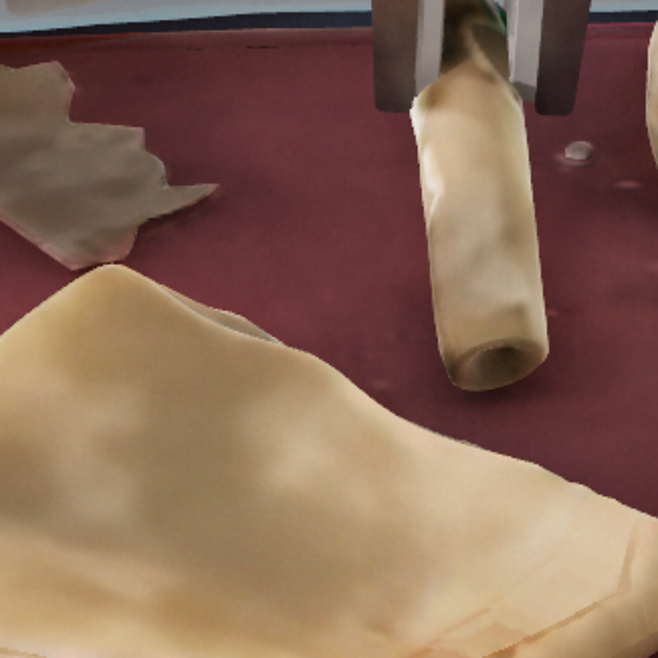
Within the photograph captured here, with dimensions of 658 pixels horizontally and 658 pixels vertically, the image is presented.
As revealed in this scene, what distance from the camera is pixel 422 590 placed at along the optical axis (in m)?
0.31

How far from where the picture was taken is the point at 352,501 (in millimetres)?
322

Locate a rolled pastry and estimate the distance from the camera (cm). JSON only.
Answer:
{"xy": [491, 182], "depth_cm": 37.5}

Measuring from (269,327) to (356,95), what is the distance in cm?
5.8

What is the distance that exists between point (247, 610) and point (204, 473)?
0.068 feet

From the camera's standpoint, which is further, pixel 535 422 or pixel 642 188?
pixel 642 188

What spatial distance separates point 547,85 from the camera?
15.24 inches

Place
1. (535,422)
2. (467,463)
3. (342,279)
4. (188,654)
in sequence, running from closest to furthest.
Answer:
(188,654) < (467,463) < (535,422) < (342,279)

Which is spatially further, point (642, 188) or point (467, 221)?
point (642, 188)

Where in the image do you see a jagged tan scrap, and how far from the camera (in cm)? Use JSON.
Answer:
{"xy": [110, 184], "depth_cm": 40.4}

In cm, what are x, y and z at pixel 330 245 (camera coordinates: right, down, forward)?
(0.0, -1.0, 39.5)

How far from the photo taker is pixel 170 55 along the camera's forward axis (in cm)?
43.7

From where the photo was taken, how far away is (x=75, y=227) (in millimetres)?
395

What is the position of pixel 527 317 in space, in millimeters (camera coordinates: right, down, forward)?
(21, -1, 362)

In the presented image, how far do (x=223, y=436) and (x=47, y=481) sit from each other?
0.059ft

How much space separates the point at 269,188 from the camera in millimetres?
407

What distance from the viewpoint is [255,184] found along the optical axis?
1.336 feet

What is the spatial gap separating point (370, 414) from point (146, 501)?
2.7cm

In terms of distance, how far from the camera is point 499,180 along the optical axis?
375mm
